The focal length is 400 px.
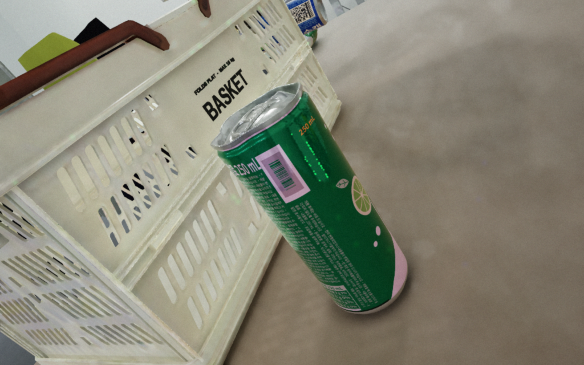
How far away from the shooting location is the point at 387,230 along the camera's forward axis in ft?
0.746

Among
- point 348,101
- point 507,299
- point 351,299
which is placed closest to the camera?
point 507,299

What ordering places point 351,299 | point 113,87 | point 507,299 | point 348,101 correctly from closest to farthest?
point 507,299, point 351,299, point 113,87, point 348,101

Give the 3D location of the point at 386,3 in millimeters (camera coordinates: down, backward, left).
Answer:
(-394, -870, -208)

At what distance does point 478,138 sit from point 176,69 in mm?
240

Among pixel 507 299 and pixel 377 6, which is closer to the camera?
pixel 507 299

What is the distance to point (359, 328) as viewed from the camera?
0.759 feet

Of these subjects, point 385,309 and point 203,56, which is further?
point 203,56

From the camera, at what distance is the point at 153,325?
0.792ft

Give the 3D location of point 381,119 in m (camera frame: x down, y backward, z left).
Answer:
(-0.069, -0.431, -0.098)

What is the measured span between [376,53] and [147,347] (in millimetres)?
526

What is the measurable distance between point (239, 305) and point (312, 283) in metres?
0.056

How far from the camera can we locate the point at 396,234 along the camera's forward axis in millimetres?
276

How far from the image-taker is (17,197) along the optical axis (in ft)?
0.646

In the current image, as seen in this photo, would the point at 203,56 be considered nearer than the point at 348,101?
Yes

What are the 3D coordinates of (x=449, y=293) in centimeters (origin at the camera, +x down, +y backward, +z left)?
(6.1, -21.6, -8.6)

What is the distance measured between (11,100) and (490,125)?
0.320 meters

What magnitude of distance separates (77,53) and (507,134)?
29.5 cm

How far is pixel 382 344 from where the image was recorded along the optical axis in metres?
0.214

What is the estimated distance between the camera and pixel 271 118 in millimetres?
173

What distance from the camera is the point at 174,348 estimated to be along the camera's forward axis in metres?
0.253

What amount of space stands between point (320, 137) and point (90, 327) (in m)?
0.235

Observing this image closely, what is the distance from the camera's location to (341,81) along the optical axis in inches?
24.13
